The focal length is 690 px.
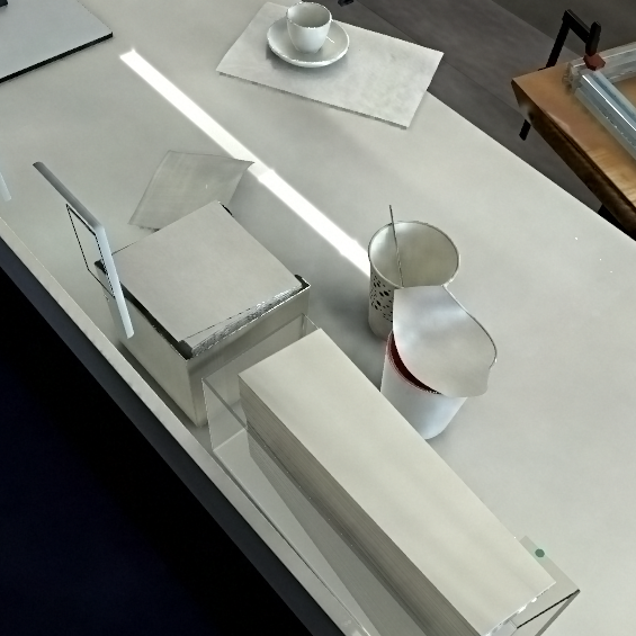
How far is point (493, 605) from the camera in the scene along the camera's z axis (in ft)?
1.338

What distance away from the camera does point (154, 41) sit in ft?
3.329

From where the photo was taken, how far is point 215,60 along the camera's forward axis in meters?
1.000

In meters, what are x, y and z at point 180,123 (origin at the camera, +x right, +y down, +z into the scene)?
(-0.179, -0.253, 0.919)

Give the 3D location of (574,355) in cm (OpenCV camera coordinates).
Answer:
(28.3, 4.2, 74.8)

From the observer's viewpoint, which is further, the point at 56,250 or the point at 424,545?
the point at 56,250

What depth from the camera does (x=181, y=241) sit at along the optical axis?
63.9 centimetres

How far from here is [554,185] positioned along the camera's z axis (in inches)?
35.49

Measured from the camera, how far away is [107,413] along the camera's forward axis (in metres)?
0.795

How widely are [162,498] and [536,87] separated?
94.7cm

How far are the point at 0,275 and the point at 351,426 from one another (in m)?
0.553

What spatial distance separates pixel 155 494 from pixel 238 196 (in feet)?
1.289

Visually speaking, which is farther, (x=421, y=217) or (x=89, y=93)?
(x=89, y=93)

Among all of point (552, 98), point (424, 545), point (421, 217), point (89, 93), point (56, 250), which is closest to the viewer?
point (424, 545)

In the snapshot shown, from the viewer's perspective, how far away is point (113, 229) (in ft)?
2.647

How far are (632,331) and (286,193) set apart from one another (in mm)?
438

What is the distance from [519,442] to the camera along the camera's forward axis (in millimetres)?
682
